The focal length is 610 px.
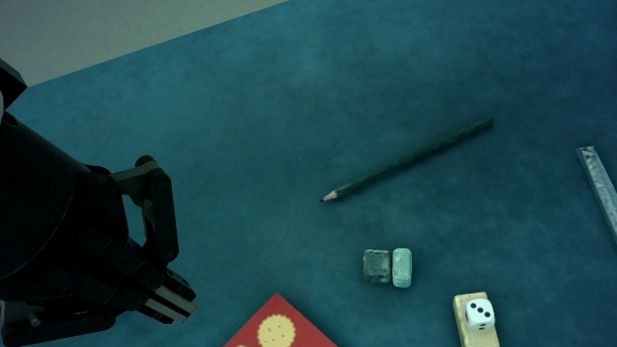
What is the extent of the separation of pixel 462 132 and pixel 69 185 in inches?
14.12

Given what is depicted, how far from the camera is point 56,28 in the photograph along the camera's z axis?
182.6 cm

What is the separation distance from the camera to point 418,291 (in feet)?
1.550

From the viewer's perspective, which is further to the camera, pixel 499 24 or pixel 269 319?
pixel 499 24

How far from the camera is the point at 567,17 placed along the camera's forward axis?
613mm

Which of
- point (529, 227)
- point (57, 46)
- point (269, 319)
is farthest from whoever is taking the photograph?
point (57, 46)

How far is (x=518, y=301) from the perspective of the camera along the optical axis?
1.504ft

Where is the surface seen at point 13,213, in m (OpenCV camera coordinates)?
(-0.129, 0.018, 0.265)

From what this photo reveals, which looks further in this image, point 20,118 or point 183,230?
point 20,118

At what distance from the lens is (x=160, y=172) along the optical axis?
12.87 inches

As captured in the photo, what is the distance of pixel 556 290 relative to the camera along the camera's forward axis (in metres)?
0.459

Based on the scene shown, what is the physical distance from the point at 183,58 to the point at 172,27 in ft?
3.885

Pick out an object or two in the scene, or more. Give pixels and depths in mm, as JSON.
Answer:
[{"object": "white die", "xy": [476, 317], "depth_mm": 421}, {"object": "long thin translucent strip", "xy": [592, 168], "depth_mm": 506}, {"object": "green pencil", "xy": [415, 156], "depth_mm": 535}]

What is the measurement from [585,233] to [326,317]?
0.215m

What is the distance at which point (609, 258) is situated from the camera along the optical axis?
1.535ft

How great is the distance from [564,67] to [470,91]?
3.60 inches

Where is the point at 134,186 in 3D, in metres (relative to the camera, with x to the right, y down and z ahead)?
(-0.094, 0.007, 0.328)

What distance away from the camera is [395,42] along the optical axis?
623 millimetres
